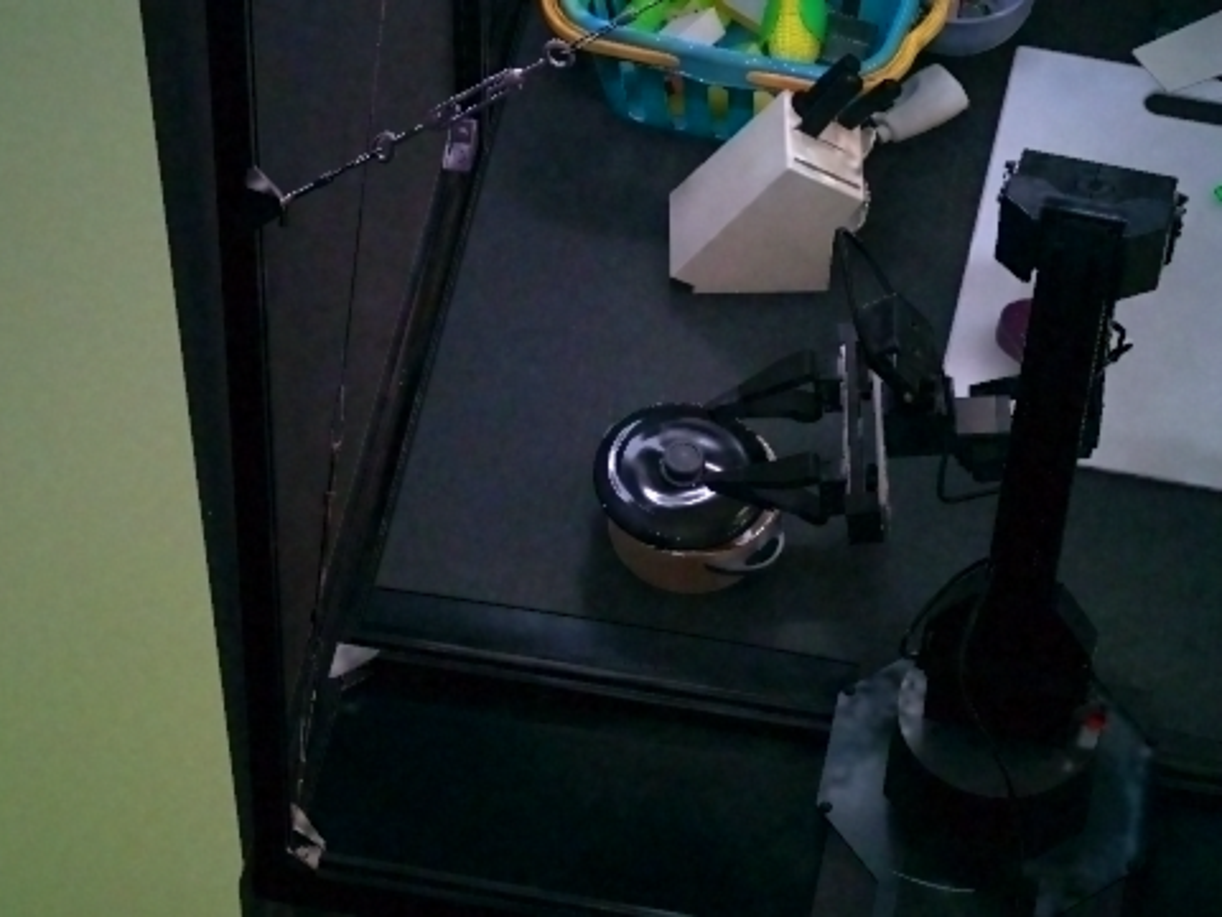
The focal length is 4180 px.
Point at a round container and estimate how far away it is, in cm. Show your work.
Pixel: (635, 554)
Endpoints: (619, 557), (783, 549)
Apparent size = √((783 − 619)² + (557 − 549)²) = 164 px
Real size ≈ 11.0 cm
Depth = focal length × real size ÷ apparent size = 4180 × 11.0 ÷ 164 = 280.4 cm
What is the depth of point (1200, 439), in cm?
279.2
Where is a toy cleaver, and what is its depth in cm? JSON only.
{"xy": [1182, 52], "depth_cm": 299.7}
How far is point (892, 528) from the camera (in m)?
2.765
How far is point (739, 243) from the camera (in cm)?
283.8
